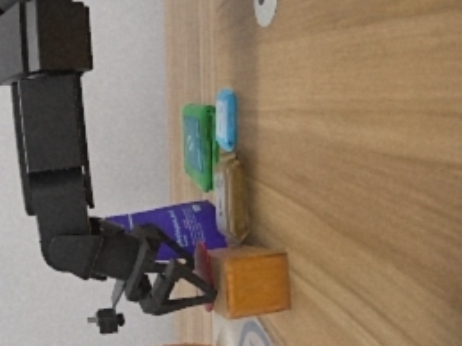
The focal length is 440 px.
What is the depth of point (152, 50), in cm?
113.5
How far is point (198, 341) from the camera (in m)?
1.001
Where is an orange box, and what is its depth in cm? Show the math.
Position in the image: (247, 289)
Edges: (214, 284), (288, 277)
Size in the image = sqrt((288 - 214)**2 + (284 - 277)**2) = 74 px
Real size ~ 8.6 cm
Distance from the camera = focal length * real size / size in the image = 440 * 8.6 / 74 = 51.1 cm
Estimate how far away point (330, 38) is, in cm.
35.4
